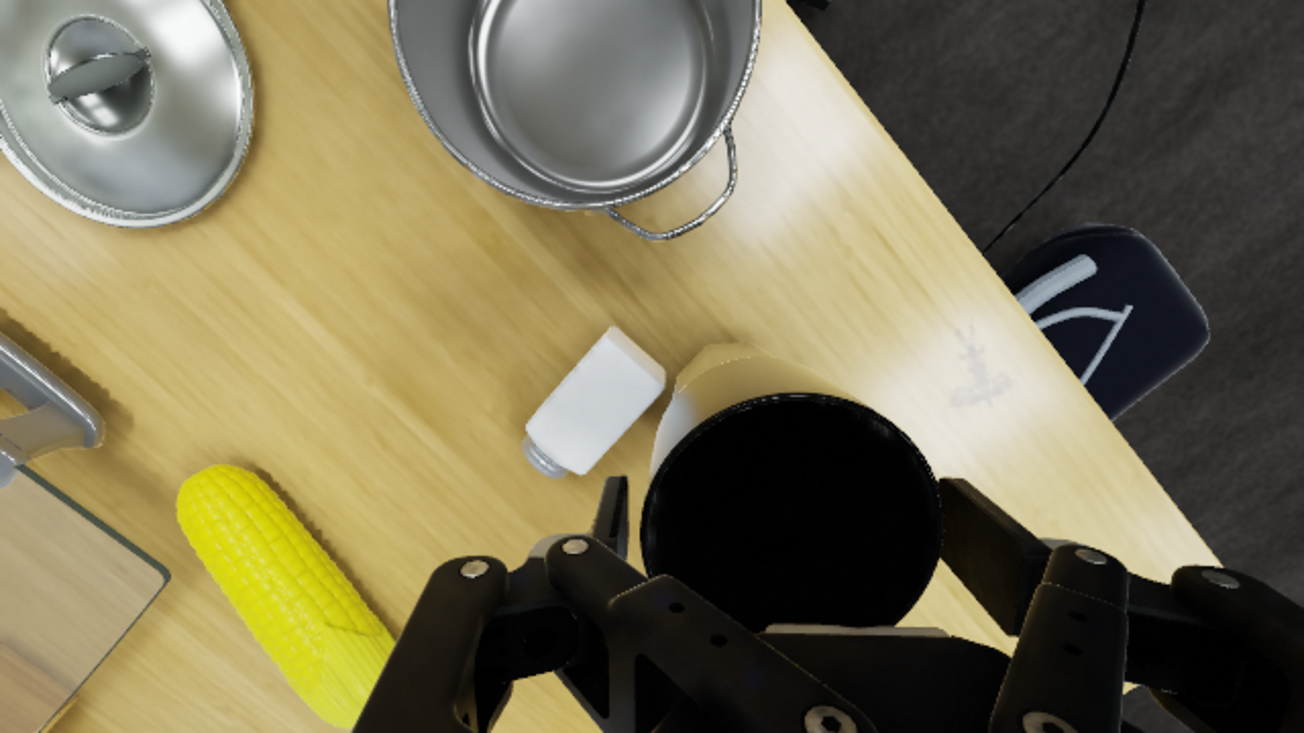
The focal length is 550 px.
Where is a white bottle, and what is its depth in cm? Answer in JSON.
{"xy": [608, 398], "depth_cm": 22.8}
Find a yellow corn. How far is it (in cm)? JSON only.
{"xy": [259, 550], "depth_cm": 25.0}
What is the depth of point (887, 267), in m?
0.25
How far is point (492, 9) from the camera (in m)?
0.23
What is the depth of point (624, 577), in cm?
9.8
